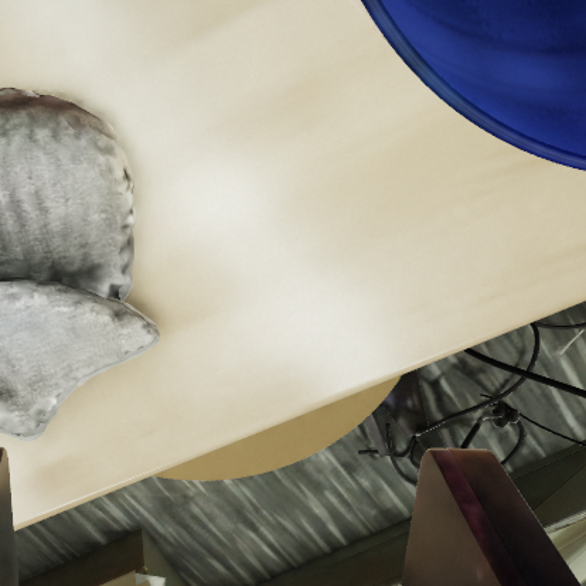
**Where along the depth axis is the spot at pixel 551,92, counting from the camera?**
roughly 121 mm

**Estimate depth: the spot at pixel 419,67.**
roughly 89 mm

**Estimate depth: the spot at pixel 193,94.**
roughly 238 mm

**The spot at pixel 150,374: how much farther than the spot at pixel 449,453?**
roughly 186 mm

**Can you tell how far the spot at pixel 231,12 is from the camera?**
roughly 230 mm

